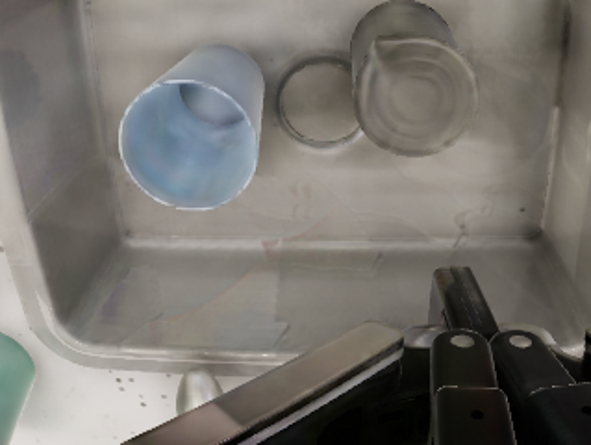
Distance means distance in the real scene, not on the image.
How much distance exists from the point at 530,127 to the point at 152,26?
0.560 feet

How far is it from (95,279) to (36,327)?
0.04 meters

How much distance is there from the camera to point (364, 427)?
0.12 meters

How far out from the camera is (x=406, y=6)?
9.41 inches

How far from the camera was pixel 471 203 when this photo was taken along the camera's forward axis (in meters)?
0.29

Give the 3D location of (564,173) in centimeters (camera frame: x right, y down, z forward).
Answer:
(11.8, -2.1, 26.9)

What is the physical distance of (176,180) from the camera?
0.794ft

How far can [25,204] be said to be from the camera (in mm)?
232

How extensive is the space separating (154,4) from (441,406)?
0.709 ft

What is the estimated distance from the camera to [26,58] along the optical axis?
22.2 centimetres

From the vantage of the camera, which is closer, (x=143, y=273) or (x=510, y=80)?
(x=510, y=80)

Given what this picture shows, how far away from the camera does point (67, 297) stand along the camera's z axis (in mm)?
267

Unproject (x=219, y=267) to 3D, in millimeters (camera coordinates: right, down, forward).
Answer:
(-35, 21, 299)

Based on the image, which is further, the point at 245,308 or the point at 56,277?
the point at 245,308

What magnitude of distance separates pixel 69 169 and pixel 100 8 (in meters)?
0.07

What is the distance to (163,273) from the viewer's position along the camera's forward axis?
0.975ft
